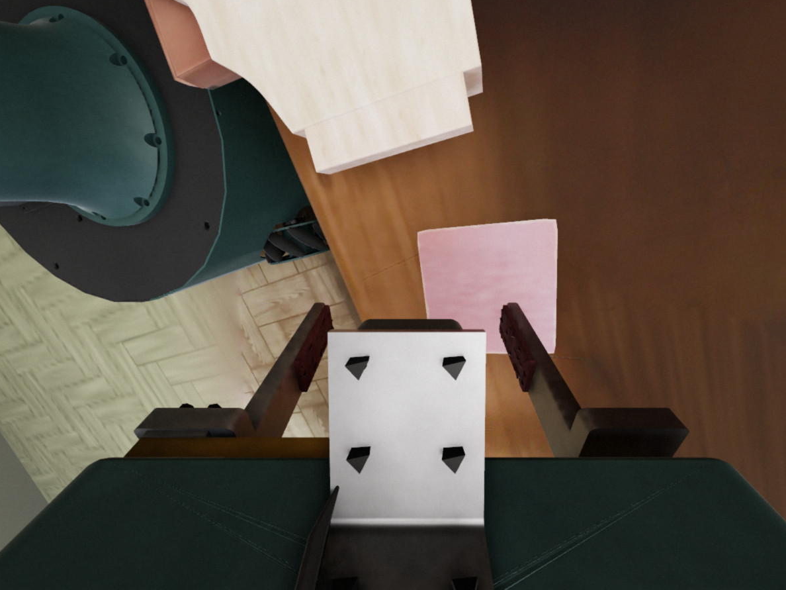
* **point [458, 112] left-right relation to gripper:** Right
* **point [429, 73] axial distance ahead of gripper:** 14 mm
* **TCP centering move for point [429, 73]:** Right 6 mm / up 106 mm
